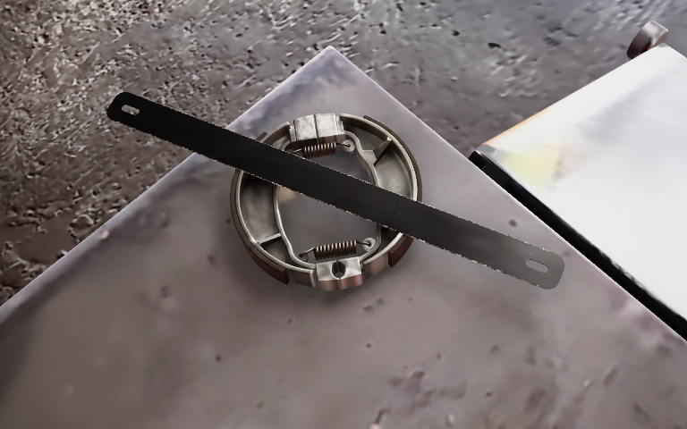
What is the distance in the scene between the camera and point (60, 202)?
2.423 feet

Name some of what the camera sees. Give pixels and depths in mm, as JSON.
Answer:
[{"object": "metal saw blade", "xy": [420, 225], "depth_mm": 475}, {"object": "metal brake shoe assembly", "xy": [253, 228], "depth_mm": 493}]

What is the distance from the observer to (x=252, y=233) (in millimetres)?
491

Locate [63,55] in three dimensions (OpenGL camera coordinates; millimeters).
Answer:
(-280, 159, -811)

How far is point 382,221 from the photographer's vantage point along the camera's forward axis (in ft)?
1.569

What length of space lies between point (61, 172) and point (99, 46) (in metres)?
0.144

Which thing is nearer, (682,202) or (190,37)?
(682,202)

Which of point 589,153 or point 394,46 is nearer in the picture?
point 589,153

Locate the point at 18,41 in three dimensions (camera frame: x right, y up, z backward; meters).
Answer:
(-0.330, 0.176, -0.822)

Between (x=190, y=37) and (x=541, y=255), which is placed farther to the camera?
(x=190, y=37)

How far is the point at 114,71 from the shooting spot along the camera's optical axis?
0.799 m

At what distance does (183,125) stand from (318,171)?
9.4 cm

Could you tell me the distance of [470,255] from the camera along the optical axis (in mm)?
465

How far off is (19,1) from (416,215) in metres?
0.575

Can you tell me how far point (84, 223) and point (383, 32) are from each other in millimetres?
338

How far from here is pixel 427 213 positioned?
47.9 cm

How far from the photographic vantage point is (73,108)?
0.782 meters

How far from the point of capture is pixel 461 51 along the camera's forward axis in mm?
784
